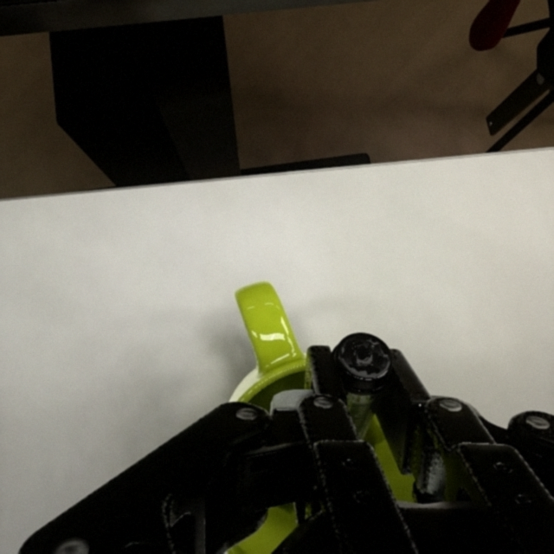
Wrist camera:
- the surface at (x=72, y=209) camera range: 288 mm.
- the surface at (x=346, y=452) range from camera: 98 mm.
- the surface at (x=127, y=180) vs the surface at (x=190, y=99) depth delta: 244 mm.
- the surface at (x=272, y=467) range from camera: 117 mm.
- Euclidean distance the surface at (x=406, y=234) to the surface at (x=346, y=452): 214 mm.
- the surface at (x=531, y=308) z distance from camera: 295 mm.
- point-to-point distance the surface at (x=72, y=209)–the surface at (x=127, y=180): 527 mm.
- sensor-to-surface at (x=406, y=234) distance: 296 mm.
